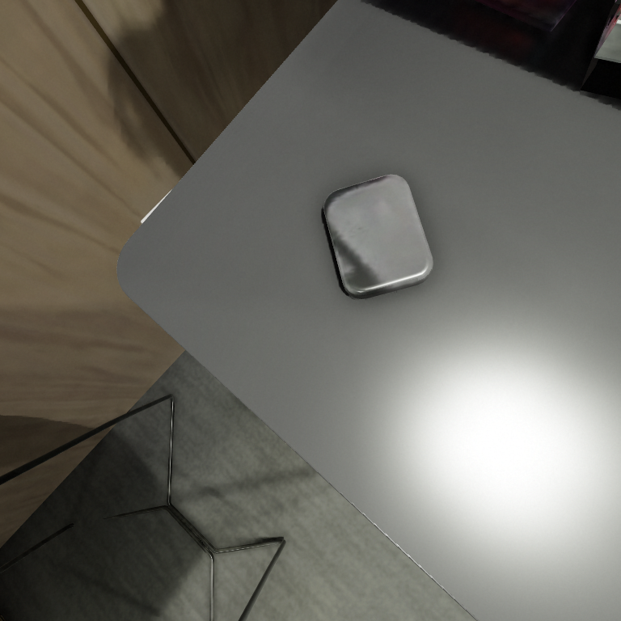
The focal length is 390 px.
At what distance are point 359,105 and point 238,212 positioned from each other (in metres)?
0.065

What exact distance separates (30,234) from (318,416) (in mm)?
570

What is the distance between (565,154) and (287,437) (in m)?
0.141

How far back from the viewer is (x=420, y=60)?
0.157m

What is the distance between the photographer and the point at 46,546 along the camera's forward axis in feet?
3.494

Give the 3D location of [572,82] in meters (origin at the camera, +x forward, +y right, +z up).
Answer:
(0.144, 0.098, 0.085)

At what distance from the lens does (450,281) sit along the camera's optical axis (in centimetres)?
13.5

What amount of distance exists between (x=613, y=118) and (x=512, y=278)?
0.231 ft

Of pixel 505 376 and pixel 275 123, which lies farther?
pixel 275 123

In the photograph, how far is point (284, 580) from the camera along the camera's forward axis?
0.969 m

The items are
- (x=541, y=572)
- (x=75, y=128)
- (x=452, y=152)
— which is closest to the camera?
(x=541, y=572)

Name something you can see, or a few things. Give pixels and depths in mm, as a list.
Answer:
- small rounded block (365, 238): 136 mm

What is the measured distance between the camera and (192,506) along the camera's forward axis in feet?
3.406

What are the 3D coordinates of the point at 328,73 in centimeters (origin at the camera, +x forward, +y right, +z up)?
(16.3, 0.8, 10.0)

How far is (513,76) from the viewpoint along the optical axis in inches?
5.85

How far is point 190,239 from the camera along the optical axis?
156mm

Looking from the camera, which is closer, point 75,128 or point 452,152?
point 452,152

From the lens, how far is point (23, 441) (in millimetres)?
830
